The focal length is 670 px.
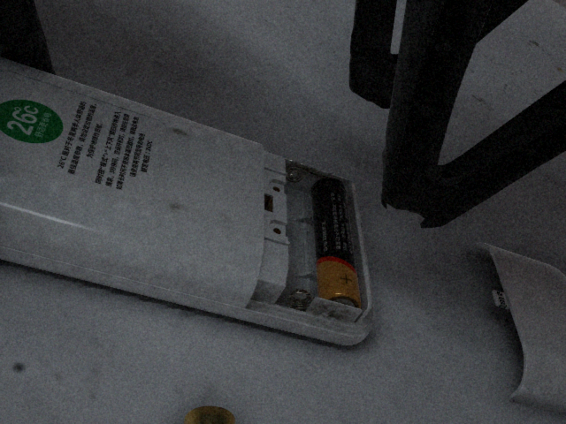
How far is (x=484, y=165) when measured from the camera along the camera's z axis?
13.6 centimetres

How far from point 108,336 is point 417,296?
93 mm

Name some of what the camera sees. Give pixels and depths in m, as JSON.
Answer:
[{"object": "battery", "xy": [327, 215], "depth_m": 0.180}]

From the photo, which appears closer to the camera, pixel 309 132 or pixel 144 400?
pixel 144 400

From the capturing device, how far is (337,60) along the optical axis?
0.924 feet

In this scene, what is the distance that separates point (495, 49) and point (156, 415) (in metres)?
0.307

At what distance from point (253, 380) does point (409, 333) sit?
0.052m

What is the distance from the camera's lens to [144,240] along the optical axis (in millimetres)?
144

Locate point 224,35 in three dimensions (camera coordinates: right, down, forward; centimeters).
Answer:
(-2.2, -6.7, 25.6)

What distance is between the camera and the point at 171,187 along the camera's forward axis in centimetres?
15.5

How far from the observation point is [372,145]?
245 mm

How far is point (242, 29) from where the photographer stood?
0.266 metres

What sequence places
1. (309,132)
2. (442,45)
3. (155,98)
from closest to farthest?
(442,45) < (155,98) < (309,132)

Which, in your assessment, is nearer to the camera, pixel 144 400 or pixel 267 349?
pixel 144 400

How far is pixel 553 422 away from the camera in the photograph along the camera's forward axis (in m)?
0.182

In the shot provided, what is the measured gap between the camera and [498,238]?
0.773 ft

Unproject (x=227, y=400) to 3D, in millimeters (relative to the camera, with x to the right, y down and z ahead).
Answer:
(-12, 41, 145)

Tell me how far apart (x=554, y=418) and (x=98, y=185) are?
0.135 metres
